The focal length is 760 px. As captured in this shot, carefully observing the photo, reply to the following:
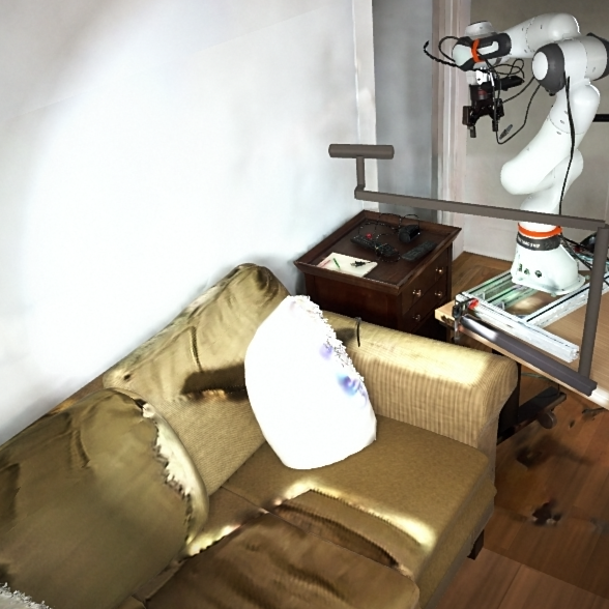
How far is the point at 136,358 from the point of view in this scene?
6.631ft

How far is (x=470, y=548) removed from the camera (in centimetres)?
233.5

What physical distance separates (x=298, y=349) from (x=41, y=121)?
85.6 cm

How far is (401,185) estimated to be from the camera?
166.76 inches

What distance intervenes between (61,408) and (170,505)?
14.62 inches

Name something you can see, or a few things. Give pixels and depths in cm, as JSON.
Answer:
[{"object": "fringed throw pillow", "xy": [300, 400], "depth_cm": 205.4}]

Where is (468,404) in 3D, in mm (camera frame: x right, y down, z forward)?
(441, 269, 2050)

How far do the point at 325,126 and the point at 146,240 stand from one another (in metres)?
0.943

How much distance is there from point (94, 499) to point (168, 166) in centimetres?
95.3

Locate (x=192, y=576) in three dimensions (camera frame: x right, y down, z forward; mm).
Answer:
(-267, 647, 1806)

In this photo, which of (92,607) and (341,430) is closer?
(92,607)

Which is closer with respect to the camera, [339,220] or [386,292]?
[386,292]

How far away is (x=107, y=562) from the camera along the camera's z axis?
1709 millimetres

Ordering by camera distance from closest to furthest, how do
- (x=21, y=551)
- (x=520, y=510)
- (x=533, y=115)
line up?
(x=21, y=551)
(x=520, y=510)
(x=533, y=115)

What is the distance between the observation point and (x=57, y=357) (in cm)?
199.6

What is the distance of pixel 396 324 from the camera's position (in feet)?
8.699

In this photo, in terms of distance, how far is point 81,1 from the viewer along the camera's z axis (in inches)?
71.25

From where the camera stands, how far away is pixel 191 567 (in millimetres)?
1832
